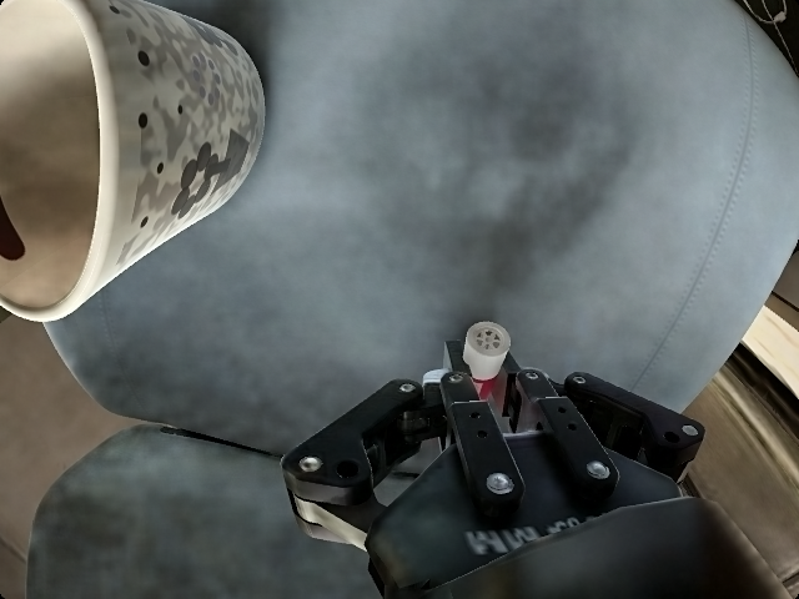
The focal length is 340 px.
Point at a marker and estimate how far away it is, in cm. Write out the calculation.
Pixel: (488, 361)
Edges: (464, 351), (500, 366)
Apparent size = sqrt((500 - 464)**2 + (366 - 351)**2) = 39 px
Physical size ~ 1.6 cm
Depth = focal length * physical size / apparent size = 340 * 1.6 / 39 = 13.9 cm
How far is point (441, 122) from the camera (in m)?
0.132
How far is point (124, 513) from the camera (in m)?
0.156
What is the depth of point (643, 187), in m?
0.134
